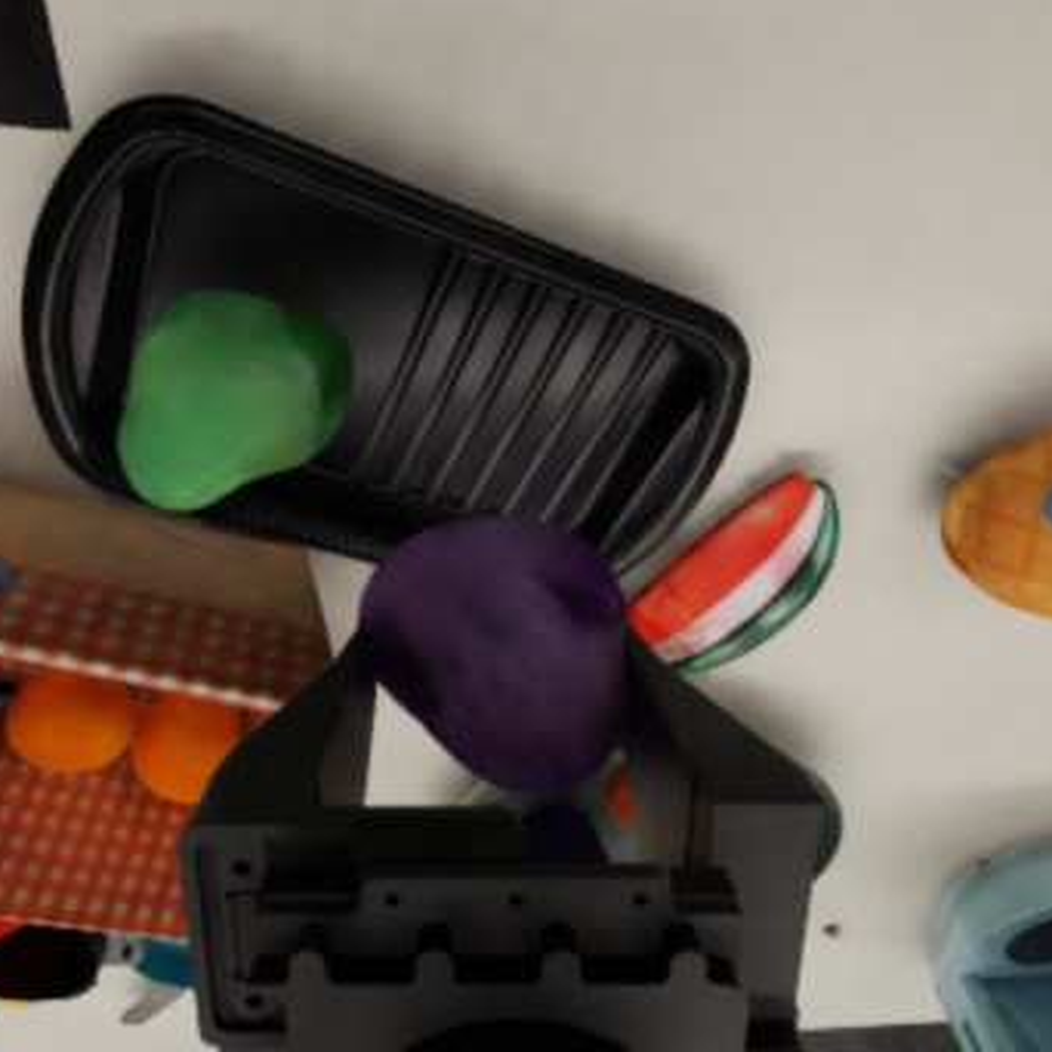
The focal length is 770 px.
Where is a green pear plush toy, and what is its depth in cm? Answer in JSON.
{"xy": [226, 374], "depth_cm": 23.2}
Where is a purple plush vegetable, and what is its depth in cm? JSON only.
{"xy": [507, 664], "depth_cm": 17.8}
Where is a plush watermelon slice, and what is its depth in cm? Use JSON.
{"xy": [763, 593], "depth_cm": 33.9}
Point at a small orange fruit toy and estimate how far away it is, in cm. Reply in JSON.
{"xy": [57, 729], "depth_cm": 34.0}
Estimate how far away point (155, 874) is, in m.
0.362
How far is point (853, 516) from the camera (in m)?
0.366
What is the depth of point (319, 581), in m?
0.368
